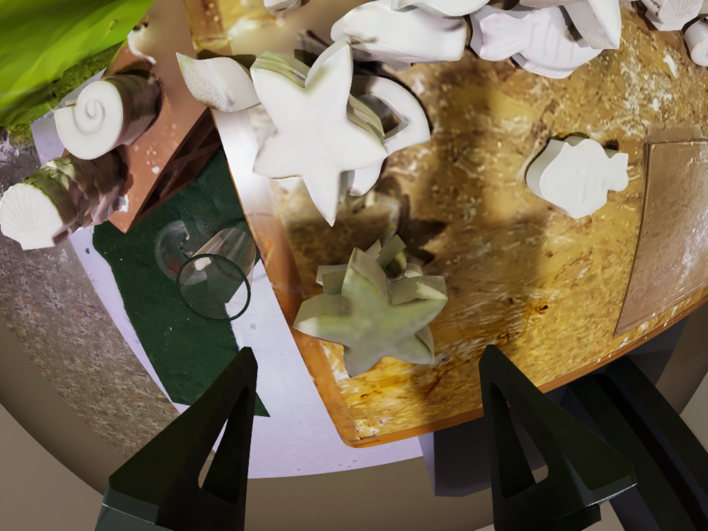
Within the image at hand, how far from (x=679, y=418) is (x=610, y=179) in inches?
17.87

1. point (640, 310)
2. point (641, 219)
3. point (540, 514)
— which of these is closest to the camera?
point (540, 514)

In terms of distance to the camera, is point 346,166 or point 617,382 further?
point 617,382

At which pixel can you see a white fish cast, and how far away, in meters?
(583, 188), 0.157 meters

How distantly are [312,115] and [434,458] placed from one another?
0.534m

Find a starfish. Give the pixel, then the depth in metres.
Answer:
[303,143], 0.104 metres

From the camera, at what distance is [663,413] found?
296 mm

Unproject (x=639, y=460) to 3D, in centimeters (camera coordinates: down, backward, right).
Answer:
(26.3, -26.2, 38.6)

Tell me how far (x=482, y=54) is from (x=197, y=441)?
0.592 feet

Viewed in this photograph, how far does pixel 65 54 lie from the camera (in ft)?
0.904

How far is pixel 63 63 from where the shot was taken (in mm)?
300

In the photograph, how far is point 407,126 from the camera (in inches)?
5.63

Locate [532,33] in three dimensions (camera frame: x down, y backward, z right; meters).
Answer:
(-0.105, -0.105, 0.081)

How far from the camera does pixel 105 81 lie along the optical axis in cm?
16.9

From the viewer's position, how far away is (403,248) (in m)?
0.150

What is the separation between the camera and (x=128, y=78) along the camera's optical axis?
0.199 m

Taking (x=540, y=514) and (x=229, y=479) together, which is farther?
(x=229, y=479)

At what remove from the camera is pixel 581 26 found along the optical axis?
0.087 meters

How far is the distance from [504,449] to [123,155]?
359 mm
